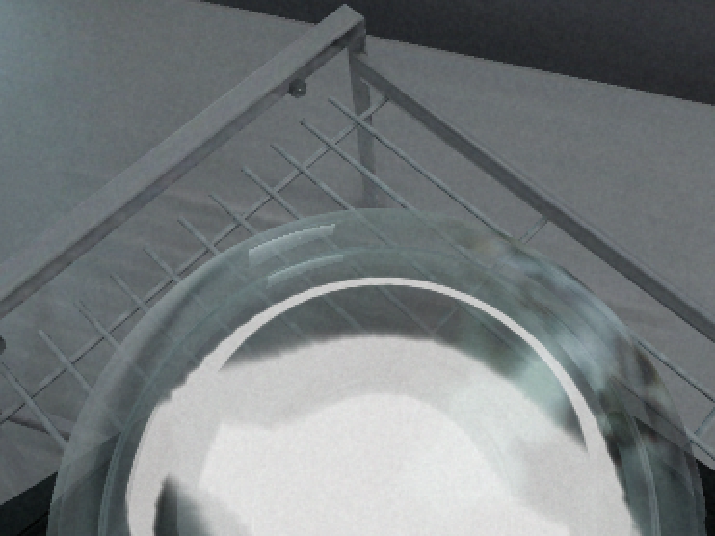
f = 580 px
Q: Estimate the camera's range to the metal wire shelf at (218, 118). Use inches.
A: About 9.3 in from the camera.
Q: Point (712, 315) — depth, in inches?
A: 8.0 in or so.
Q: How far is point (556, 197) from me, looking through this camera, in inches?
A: 9.0 in, roughly.
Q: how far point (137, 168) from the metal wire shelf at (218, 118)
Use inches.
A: It's about 1.4 in.
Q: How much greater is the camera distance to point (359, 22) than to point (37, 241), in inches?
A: 1.3 in farther.
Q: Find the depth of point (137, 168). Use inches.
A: 9.0 in, roughly.
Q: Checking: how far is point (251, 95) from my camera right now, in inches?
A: Point (251, 95) sits about 9.4 in away.
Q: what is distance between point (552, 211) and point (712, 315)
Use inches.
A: It's about 2.8 in.
